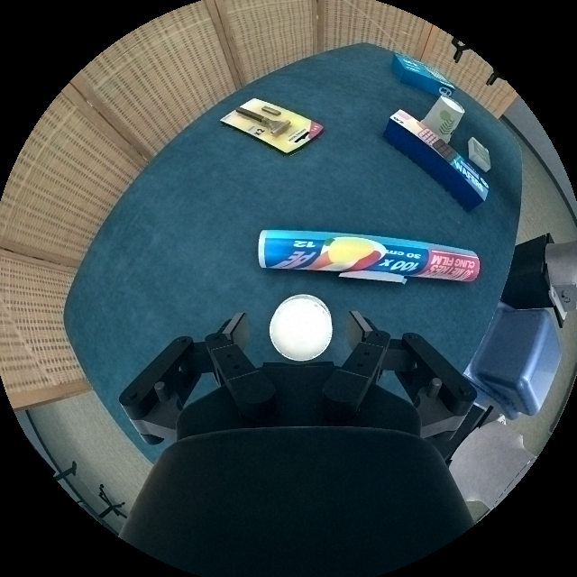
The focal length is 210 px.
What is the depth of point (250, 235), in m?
0.271
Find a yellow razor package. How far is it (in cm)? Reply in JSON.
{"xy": [285, 129], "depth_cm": 28.2}
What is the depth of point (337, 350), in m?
0.247
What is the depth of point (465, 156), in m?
0.262
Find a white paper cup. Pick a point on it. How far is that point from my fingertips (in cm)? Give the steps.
Where the fingertips would meet: at (297, 323), depth ≈ 15.3 cm
White paper cup: at (307, 319), depth ≈ 17.3 cm
Forward = object depth − fingertip depth = 17.3 − 15.3 = 2.0 cm
Right of the fingertips ≈ 1.0 cm
Down from the fingertips ≈ 0.0 cm
Straight-line distance = √(forward² + right² + down²) = √(2.0² + 1.0² + 0.0²) = 2.2 cm
